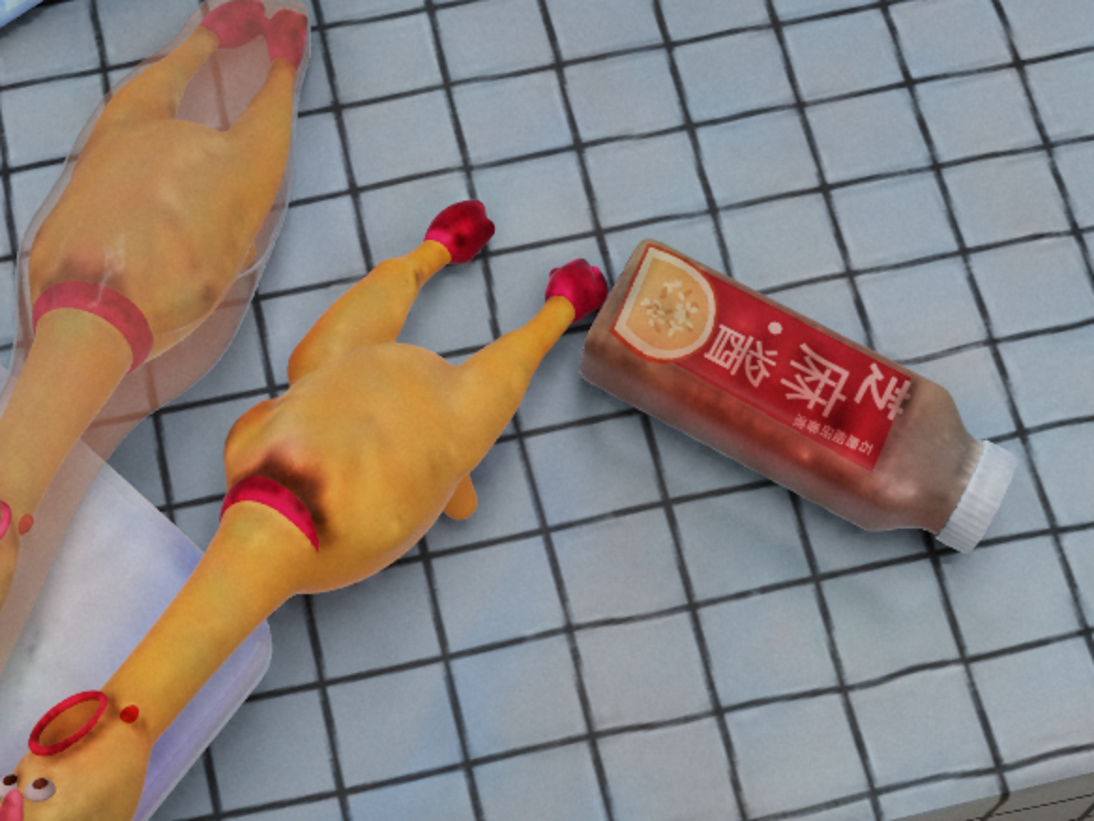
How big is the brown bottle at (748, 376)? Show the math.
Physical size ≈ 14.6 cm
Edges: (605, 300), (964, 490)
Size in the image = √((964 - 605)² + (490 - 300)²) = 406 px
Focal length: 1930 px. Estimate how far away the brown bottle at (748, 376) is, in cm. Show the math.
Distance from the camera = focal length · physical size / size in the image = 1930 · 14.6 / 406 = 69.4 cm
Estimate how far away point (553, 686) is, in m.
0.72
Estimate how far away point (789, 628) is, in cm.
72.5
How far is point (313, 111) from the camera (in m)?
0.81
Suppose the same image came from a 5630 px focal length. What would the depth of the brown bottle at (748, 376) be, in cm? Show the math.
Distance from the camera = focal length · physical size / size in the image = 5630 · 14.6 / 406 = 202.5 cm
